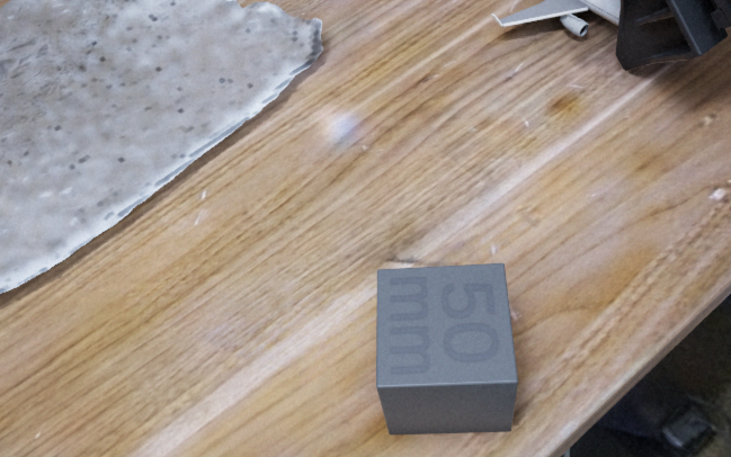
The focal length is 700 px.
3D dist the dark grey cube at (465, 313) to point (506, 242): 0.089 metres
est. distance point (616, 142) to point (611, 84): 0.045 metres
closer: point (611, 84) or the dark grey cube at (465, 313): the dark grey cube at (465, 313)
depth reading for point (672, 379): 1.150 metres
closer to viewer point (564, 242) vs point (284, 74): point (564, 242)
